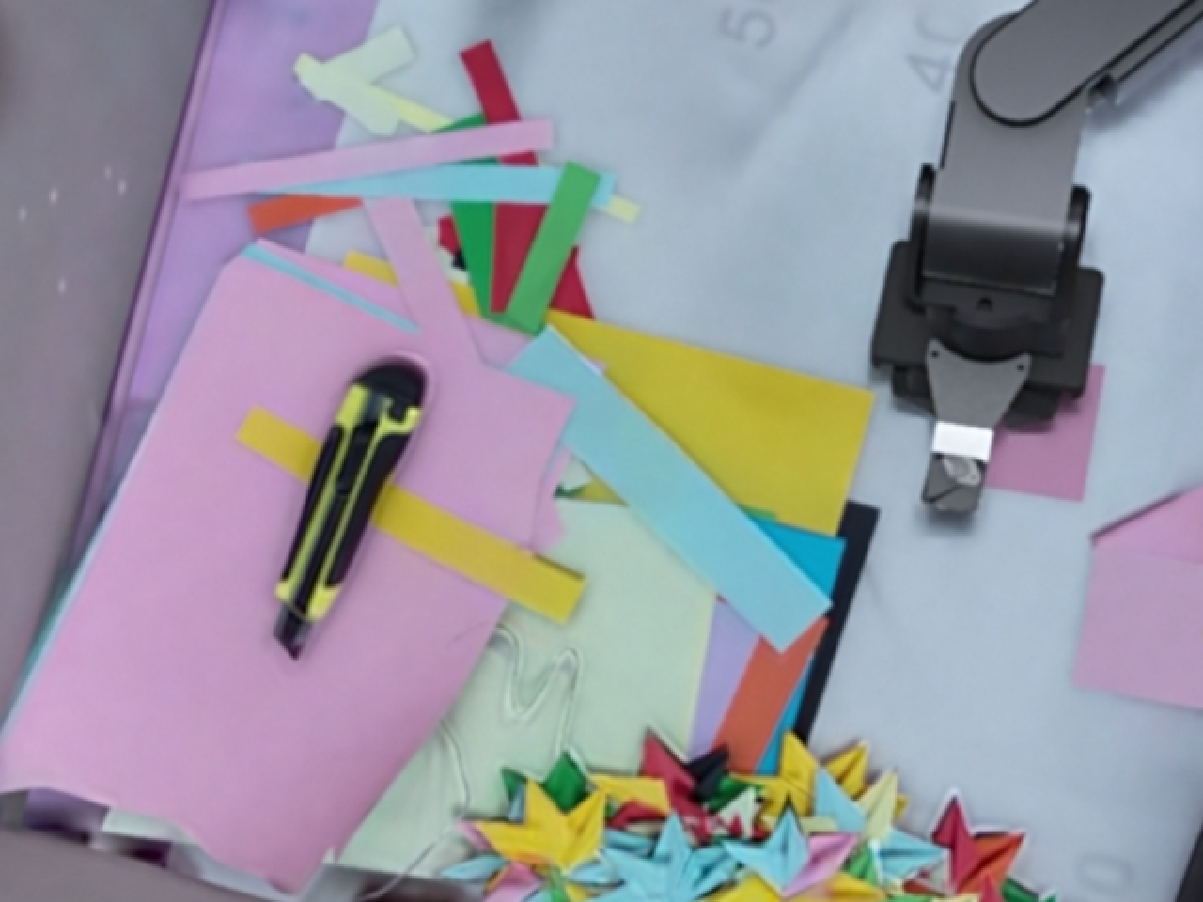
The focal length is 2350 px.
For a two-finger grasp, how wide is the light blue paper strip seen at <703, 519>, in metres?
0.04 metres
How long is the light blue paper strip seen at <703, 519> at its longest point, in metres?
0.21 metres
